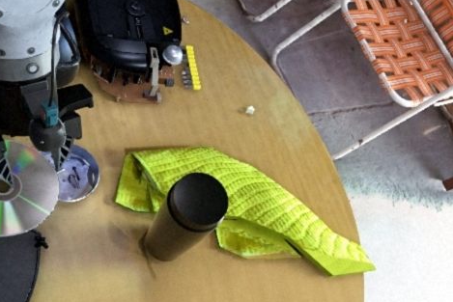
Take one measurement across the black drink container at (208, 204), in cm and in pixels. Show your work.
Real size ≈ 6.7 cm
Edges: (164, 197), (204, 237)
Size in the image = sqrt((204 - 164)^2 + (237 - 197)^2) = 57 px
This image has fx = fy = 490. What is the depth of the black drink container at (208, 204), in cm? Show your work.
Depth = focal length * real size / size in the image = 490 * 6.7 / 57 = 57.6 cm
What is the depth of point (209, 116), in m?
0.824
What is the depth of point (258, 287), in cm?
73.9
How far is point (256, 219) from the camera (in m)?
0.750
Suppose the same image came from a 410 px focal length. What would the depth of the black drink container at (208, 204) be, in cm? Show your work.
Depth = focal length * real size / size in the image = 410 * 6.7 / 57 = 48.2 cm
